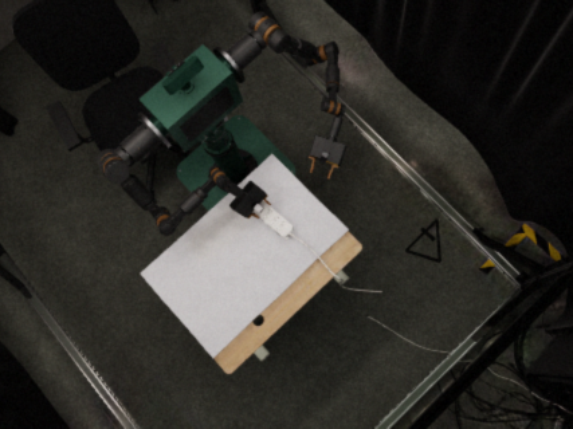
Q1. How far apart, point to point, are the spot at (503, 168) and the white power strip near (283, 232)?
A. 0.26 metres B. 0.44 metres C. 0.75 metres D. 1.27 metres
A1. D.

Q2. What distance separates the spot at (503, 168) from the camera?
A. 4.81 metres B. 7.90 metres C. 2.93 metres
A2. C.

Q3. From the spot at (545, 91), how far is the spot at (220, 20)?
A. 3.50 metres B. 2.10 metres
A3. B.

Q4. Camera distance of the white power strip near (283, 232)?
A. 5.30 metres B. 2.47 metres
A4. B.

Q5. Based on this photo, what's the distance between the spot at (75, 370) and the spot at (470, 187)?
A. 3.37 metres B. 2.41 metres C. 1.72 metres
A5. B.

